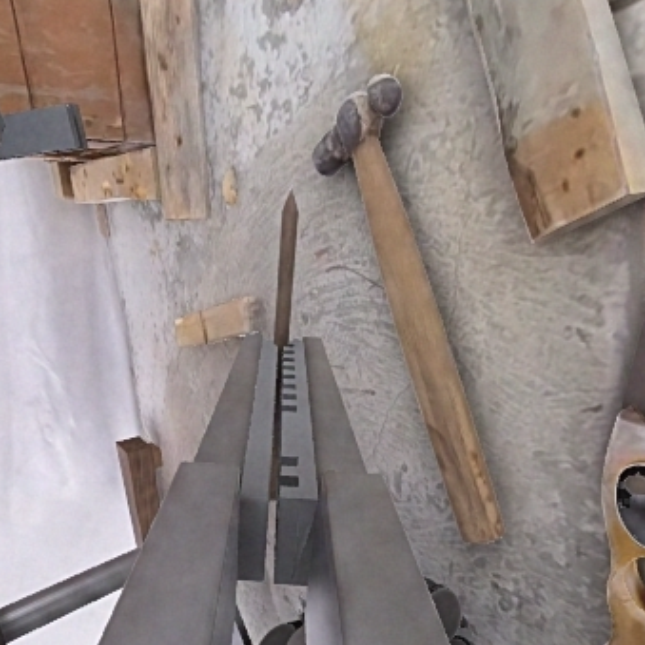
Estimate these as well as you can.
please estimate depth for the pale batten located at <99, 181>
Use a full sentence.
The pale batten located at <99, 181> lies at roughly 0.688 metres from the camera.
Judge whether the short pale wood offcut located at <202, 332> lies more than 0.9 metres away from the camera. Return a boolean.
False
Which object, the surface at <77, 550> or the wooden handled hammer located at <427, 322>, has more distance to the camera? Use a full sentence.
Comparing the wooden handled hammer located at <427, 322> and the surface at <77, 550>, the more distant object is the surface at <77, 550>.
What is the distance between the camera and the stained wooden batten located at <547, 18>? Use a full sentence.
Measured from the camera, the stained wooden batten located at <547, 18> is 0.284 metres away.
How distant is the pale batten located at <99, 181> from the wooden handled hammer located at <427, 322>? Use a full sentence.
The segment joining the wooden handled hammer located at <427, 322> and the pale batten located at <99, 181> has a length of 0.532 metres.
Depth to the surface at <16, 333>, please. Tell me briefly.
The depth at the surface at <16, 333> is 0.768 metres.
